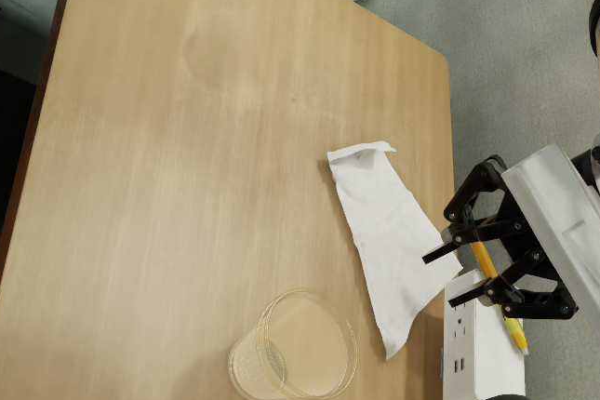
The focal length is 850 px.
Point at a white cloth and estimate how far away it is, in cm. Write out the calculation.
Position in the image: (388, 222)
Opposite edges: (374, 142), (423, 308)
Size in the image = sqrt((423 - 374)**2 + (308 - 142)**2) = 173 px
Actual size ~ 18.3 cm
Depth = focal length * actual size / size in the image = 850 * 18.3 / 173 = 89.9 cm
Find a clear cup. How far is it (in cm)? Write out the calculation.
Position in the image: (316, 358)
Opposite edges: (270, 307), (348, 385)
Size in the image = sqrt((348 - 270)**2 + (385 - 307)**2) = 110 px
Actual size ~ 9.2 cm
Depth = focal length * actual size / size in the image = 850 * 9.2 / 110 = 71.1 cm
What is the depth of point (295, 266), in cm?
81.3
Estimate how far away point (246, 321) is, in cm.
75.3
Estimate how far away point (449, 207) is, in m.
0.670
